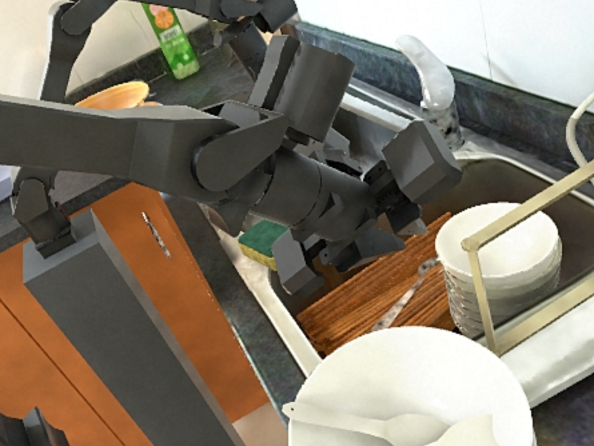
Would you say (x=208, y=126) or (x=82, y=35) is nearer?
(x=208, y=126)

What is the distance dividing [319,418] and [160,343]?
711 mm

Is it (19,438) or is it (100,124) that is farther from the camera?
(19,438)

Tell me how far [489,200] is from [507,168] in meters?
0.071

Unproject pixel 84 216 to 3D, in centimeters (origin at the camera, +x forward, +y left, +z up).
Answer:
(100.5, 38.9, 1.1)

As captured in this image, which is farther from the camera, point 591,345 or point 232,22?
point 232,22

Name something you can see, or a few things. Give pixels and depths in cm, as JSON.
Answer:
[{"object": "white spoon", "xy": [419, 431], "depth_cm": 41.7}, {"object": "green dish soap bottle", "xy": [167, 16], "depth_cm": 134.7}]

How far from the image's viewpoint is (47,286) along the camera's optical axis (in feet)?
2.983

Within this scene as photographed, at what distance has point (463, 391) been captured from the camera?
0.427 m

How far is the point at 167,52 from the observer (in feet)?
4.554

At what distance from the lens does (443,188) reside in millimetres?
443

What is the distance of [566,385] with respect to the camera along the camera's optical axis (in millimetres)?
460

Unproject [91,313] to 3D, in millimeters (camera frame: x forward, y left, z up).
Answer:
(966, 361, -158)

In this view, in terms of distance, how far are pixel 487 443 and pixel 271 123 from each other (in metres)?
0.257

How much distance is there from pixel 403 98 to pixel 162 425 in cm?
79.0

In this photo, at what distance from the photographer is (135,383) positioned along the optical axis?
1072mm

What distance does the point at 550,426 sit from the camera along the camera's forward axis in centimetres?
45.7

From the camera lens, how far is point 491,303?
0.597 m
